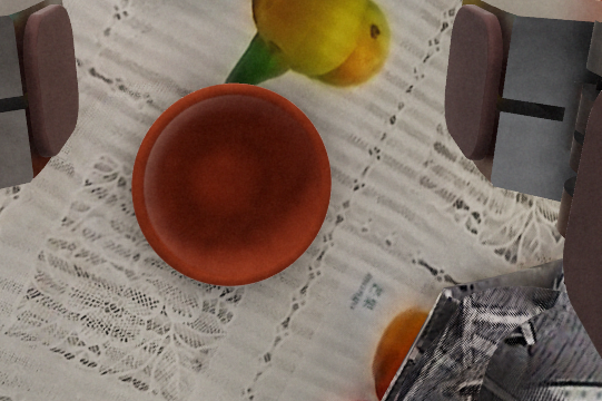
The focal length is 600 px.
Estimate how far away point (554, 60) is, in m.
0.104
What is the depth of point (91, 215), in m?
0.240
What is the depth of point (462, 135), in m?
0.128
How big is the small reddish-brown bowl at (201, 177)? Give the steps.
Actual size ~ 7.4 cm
Edges: (231, 83), (231, 285)
Size in pixels = 285 - 83 = 202 px
